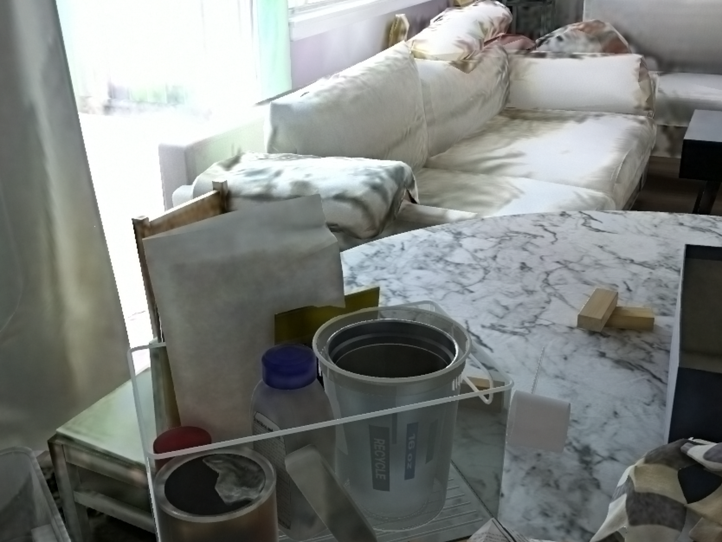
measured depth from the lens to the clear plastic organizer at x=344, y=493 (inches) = 24
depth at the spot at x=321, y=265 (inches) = 25
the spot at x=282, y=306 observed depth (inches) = 25
